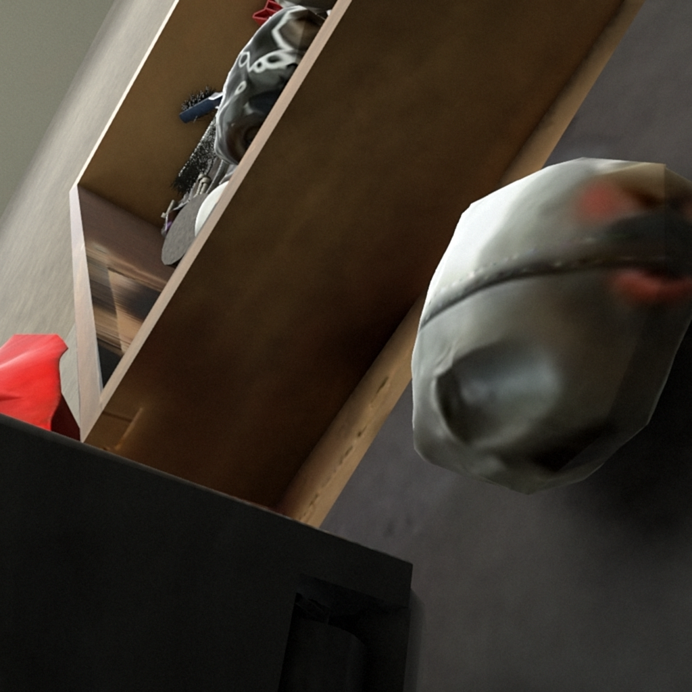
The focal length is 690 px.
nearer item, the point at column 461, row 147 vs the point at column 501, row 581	the point at column 501, row 581
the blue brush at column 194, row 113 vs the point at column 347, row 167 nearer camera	the point at column 347, row 167
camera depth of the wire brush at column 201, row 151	607 mm
